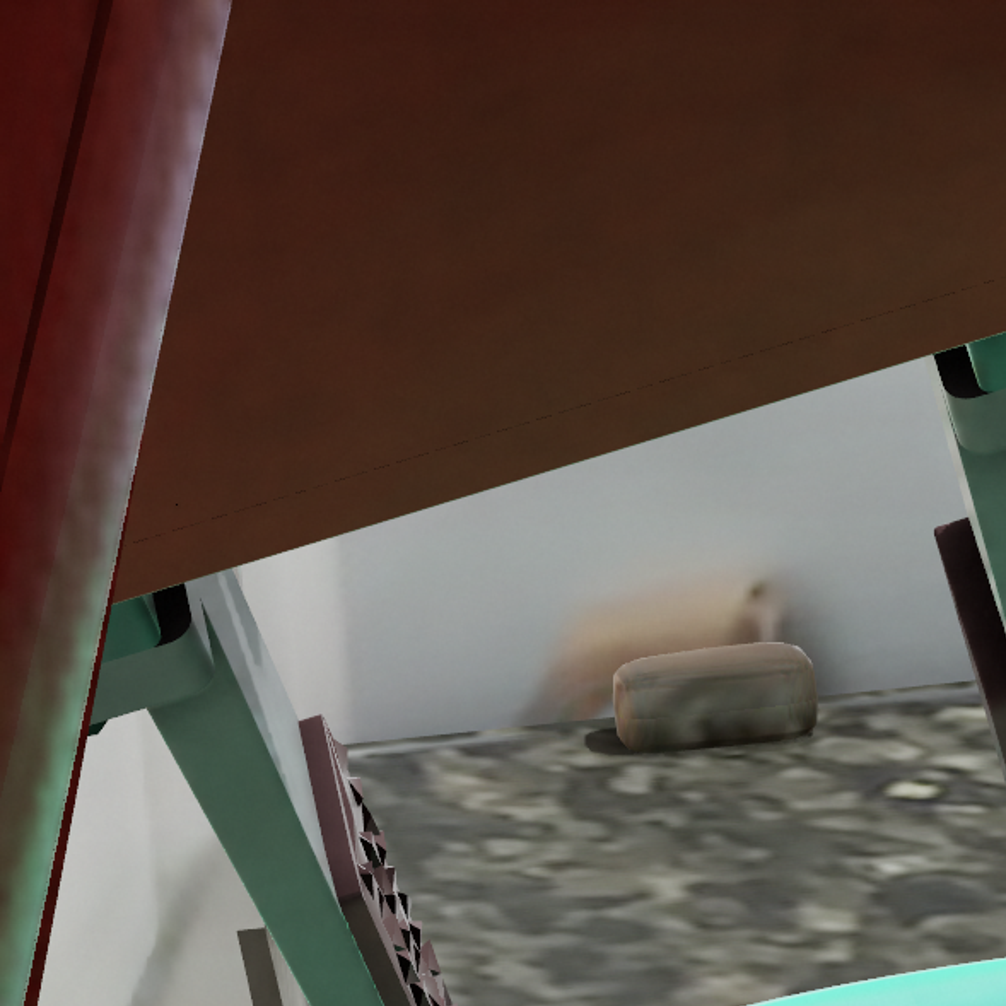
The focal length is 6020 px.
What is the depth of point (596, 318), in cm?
40.7
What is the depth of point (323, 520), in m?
0.416
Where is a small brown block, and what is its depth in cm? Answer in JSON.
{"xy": [680, 692], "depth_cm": 105.1}
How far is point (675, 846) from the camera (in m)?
1.010
